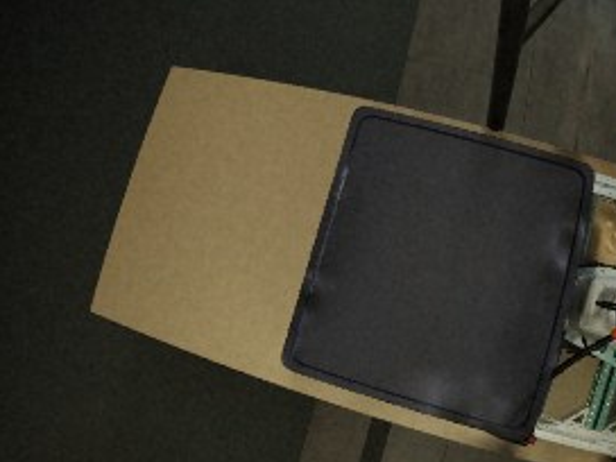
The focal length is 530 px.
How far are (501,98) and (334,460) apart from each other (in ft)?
4.384

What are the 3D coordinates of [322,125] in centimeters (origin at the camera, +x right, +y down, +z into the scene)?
(3.0, -21.9, 108.3)

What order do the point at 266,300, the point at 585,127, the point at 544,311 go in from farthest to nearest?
the point at 585,127, the point at 266,300, the point at 544,311

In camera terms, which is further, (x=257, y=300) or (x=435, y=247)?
(x=257, y=300)

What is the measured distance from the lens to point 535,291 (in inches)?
29.95

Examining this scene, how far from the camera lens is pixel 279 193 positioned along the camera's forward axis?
108.0 centimetres

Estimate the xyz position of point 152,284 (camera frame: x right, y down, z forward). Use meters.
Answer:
(-0.339, 0.115, 1.115)

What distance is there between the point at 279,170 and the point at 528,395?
652mm

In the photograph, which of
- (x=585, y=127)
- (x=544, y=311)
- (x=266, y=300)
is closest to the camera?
(x=544, y=311)

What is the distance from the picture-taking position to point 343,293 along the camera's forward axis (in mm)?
828

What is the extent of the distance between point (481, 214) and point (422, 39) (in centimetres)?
128.6

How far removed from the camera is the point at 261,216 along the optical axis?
3.546 feet

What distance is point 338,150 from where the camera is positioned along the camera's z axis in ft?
3.497

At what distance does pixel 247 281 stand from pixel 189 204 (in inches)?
8.62

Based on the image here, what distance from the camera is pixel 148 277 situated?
1.120m

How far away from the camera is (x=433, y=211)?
0.818m

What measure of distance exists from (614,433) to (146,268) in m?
1.022

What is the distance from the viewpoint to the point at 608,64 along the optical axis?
5.488 feet

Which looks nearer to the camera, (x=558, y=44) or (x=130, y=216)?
(x=130, y=216)

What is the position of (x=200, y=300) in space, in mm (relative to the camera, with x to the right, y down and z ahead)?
(-226, 144, 1082)

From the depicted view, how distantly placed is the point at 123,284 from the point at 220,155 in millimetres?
362

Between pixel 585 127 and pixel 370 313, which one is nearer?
pixel 370 313

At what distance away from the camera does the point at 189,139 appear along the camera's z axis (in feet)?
3.782
